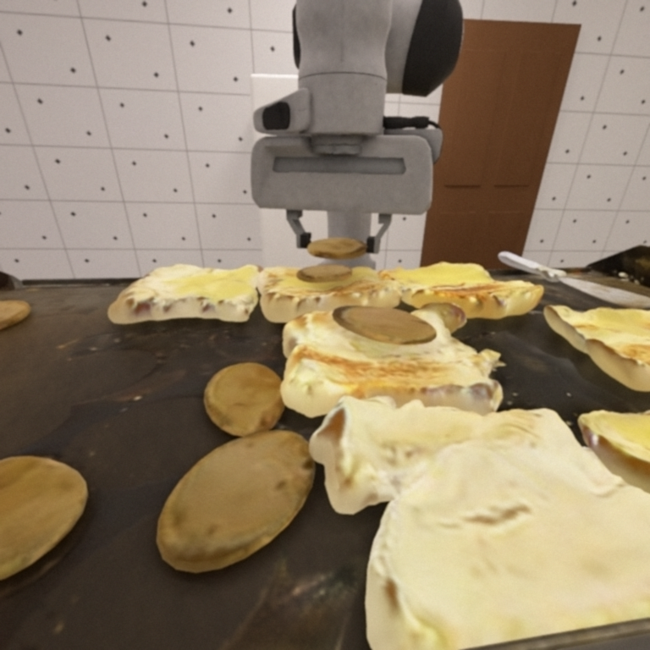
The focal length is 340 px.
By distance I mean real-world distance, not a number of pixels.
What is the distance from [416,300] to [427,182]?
137 millimetres

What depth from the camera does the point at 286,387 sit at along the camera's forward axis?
0.251 m

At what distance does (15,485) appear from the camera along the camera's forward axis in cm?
18.8

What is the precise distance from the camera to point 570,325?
1.162 feet

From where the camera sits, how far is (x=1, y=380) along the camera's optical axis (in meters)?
0.294

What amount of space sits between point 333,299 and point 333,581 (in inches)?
11.05

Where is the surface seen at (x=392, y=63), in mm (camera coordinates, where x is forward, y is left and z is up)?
(368, -73, 283)

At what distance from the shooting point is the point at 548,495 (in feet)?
0.570

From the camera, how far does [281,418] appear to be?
256 millimetres

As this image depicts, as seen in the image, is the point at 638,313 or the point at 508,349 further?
the point at 638,313

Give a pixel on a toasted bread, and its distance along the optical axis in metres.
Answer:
[630, 350], 0.301 metres

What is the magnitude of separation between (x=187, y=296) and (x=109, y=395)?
153 mm

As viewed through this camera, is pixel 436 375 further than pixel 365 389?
Yes

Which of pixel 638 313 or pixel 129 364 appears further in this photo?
pixel 638 313

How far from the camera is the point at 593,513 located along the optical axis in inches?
6.45

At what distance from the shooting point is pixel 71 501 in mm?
181

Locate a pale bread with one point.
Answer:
(238,303)

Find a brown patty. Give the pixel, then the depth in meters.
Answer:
(325, 248), 0.388 meters

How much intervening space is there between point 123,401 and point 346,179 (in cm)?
29.6

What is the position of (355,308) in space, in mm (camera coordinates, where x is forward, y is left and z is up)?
(350, -32, 17)
